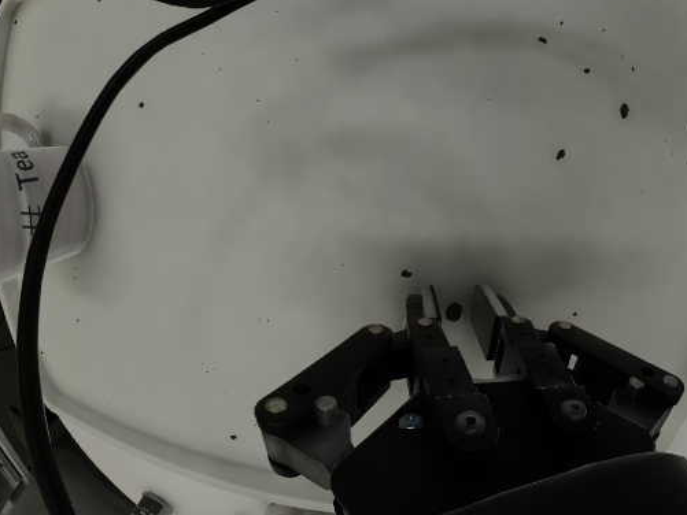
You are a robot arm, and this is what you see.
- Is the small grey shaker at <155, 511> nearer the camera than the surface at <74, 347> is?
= No.
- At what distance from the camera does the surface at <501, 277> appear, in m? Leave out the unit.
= 0.154
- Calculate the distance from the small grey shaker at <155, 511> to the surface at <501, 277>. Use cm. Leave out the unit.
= 45.2
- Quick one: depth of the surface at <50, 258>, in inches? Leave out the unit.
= 6.3
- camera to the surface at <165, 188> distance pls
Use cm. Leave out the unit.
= 16.9
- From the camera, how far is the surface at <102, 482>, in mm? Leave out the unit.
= 759
